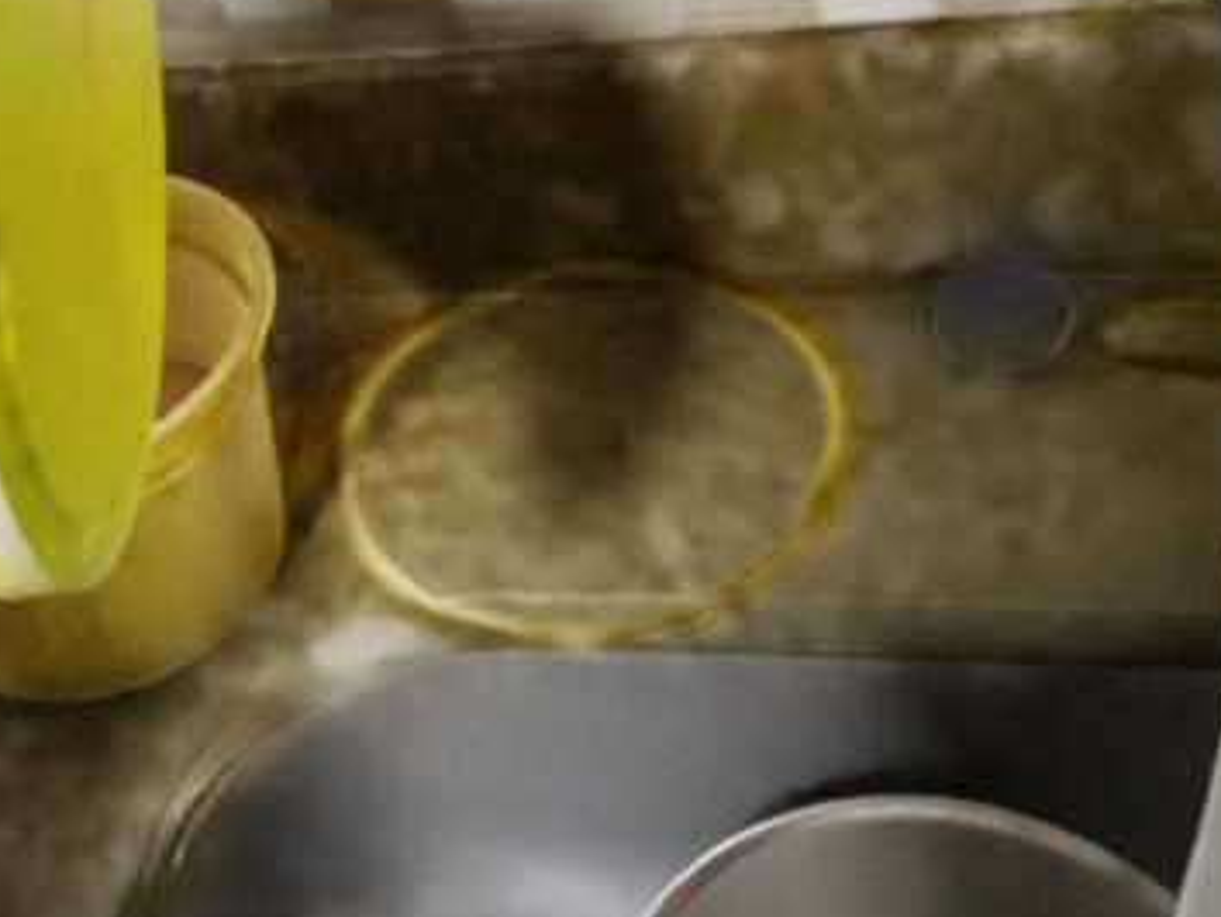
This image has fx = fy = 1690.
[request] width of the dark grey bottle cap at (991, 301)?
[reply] To fit around the dark grey bottle cap at (991, 301), the fingers should spread 31 millimeters.
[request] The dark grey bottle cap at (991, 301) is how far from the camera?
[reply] From the lens, the dark grey bottle cap at (991, 301) is about 408 millimeters away.
